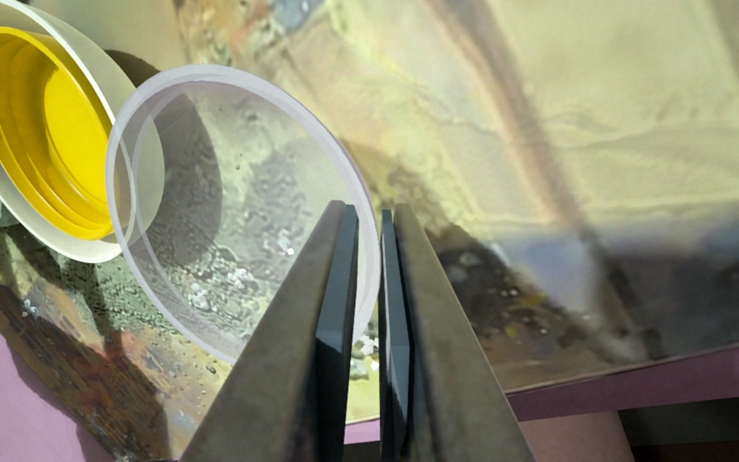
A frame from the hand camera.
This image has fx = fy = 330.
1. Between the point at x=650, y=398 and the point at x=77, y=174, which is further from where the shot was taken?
The point at x=77, y=174
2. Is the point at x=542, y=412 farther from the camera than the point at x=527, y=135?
Yes
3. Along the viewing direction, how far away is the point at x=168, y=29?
105 mm
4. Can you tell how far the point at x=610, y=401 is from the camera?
101 mm
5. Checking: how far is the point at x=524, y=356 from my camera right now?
105 mm
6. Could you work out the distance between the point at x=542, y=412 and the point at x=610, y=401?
20 mm
